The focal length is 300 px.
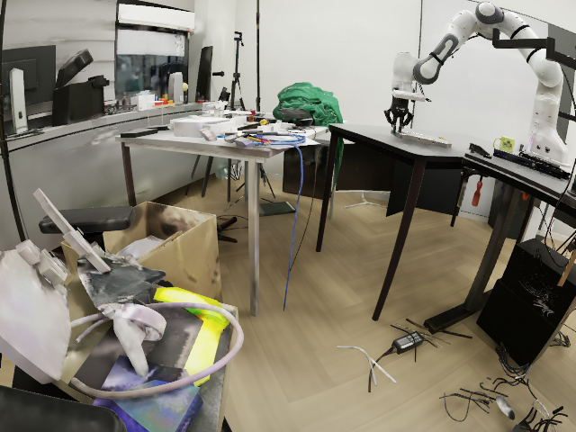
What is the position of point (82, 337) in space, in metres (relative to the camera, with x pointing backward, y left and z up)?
(-0.380, 0.341, -0.201)

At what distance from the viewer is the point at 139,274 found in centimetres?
58.7

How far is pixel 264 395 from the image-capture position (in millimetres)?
888

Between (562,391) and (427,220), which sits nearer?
(562,391)

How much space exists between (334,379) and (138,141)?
122.3 centimetres

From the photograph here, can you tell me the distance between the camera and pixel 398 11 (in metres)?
1.957

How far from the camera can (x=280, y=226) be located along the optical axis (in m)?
2.066

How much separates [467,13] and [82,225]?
1.487m

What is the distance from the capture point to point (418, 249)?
1.846 metres

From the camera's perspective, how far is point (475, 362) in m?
0.979

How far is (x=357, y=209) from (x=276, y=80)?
1.418 metres

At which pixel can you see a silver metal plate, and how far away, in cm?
(437, 141), 111.3 cm

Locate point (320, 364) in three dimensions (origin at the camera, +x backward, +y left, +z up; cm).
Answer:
(-102.7, -12.5, -56.4)

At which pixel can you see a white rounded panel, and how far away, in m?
[39, 328], 0.287 m

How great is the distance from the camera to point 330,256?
1.734 metres

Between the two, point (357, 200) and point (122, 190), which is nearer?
point (122, 190)

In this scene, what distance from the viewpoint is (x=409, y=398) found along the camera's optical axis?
2.837 feet

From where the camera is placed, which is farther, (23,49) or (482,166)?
(23,49)

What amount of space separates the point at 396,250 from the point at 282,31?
7.589ft
